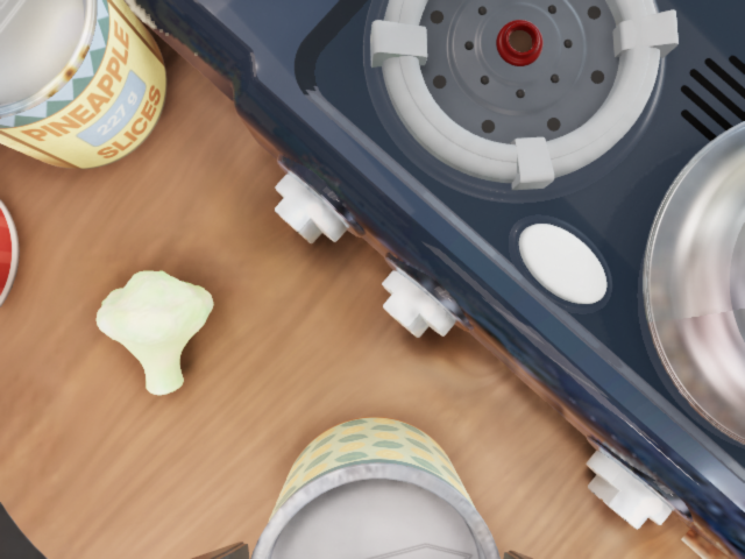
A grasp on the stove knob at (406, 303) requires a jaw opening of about 1.2 centimetres.
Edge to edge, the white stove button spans 1.7 centimetres.
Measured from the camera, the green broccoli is 15.8 centimetres away.
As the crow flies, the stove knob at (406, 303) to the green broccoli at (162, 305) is 7.6 centimetres.
